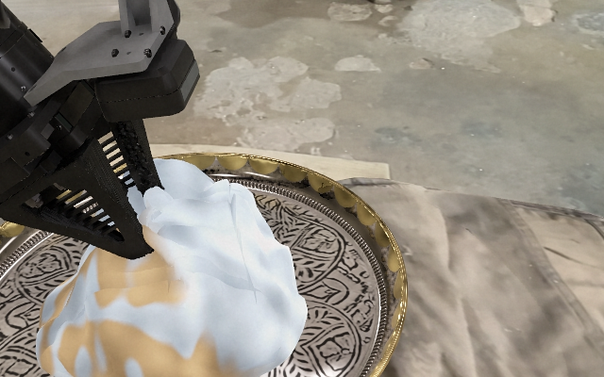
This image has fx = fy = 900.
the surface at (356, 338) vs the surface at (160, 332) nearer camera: The surface at (160, 332).
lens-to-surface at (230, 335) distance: 0.482m.
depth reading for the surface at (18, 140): 0.422m.
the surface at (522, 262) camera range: 0.679m.
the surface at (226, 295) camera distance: 0.480m.
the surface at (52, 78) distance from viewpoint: 0.424m.
